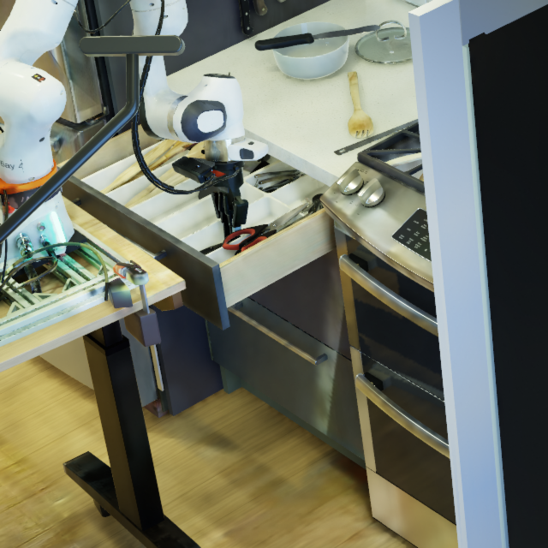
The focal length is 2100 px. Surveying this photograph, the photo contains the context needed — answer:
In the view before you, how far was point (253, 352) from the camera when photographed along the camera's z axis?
16.596ft

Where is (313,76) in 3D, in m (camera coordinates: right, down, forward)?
(0.089, -0.443, 4.708)

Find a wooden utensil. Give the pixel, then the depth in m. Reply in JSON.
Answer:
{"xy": [361, 124], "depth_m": 4.516}

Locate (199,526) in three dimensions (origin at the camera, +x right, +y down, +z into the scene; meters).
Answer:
(-0.173, 0.587, 4.890)

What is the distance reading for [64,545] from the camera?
4890 millimetres

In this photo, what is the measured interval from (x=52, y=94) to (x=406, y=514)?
1319 mm

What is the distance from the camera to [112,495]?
4794 mm

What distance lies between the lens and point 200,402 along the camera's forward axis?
5299 mm

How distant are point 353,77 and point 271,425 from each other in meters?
0.967

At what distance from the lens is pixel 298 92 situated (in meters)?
4.686

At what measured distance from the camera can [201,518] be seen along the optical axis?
16.119ft

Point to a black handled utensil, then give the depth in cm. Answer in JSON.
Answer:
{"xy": [285, 40], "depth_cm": 472.0}

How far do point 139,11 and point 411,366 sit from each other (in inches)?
36.32

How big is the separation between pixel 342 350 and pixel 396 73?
633 mm

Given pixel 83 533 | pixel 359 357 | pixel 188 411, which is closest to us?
pixel 359 357

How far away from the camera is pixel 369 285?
13.967ft

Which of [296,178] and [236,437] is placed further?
[236,437]

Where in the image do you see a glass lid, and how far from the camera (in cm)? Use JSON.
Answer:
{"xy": [379, 40], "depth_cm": 479.0}

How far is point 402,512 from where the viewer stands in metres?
4.677

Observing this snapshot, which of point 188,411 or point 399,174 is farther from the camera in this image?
point 188,411
